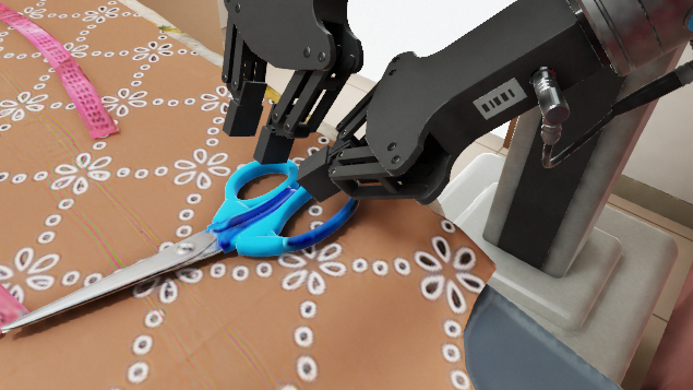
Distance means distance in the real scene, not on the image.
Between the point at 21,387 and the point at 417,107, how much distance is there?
0.649 feet

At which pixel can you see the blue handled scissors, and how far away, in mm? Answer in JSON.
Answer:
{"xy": [235, 226], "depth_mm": 270}

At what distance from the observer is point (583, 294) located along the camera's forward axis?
3.146 feet

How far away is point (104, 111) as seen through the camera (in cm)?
36.6

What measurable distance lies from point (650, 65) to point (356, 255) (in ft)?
2.007

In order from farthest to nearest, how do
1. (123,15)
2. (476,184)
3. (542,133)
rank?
1. (476,184)
2. (123,15)
3. (542,133)

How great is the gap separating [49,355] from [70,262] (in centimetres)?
5.4

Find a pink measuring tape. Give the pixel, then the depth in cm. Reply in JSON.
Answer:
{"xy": [47, 42], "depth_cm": 45.0}

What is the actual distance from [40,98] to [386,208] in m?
0.271

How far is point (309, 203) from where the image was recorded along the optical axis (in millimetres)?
297

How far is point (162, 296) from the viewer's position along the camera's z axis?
24.8 centimetres

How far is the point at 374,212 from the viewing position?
0.957 feet

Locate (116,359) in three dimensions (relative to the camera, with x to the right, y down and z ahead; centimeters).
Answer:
(-9.7, 7.0, 22.3)

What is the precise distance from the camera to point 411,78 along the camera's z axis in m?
0.242

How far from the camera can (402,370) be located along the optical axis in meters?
0.236

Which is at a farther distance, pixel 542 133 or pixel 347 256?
pixel 347 256

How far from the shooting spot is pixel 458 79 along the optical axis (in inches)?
8.42

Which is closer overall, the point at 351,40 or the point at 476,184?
the point at 351,40

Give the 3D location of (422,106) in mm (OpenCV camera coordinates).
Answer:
(32, -37, 220)
